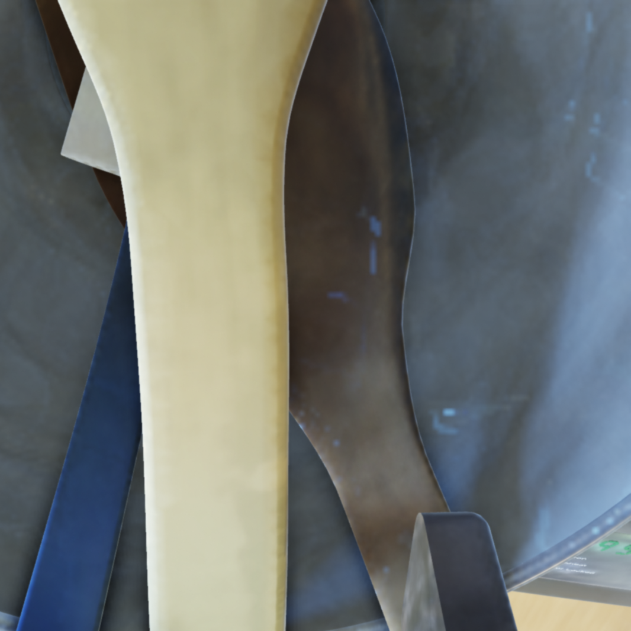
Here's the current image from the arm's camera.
### how much to nudge the hand left or right for the wooden spoon near (x=237, y=82)
5 mm right

### The distance from the gripper fingertips to point (x=332, y=576) is what?
Around 81 mm

### how far left or right do the fingers have to go to be in line with point (x=93, y=110)
26 mm left

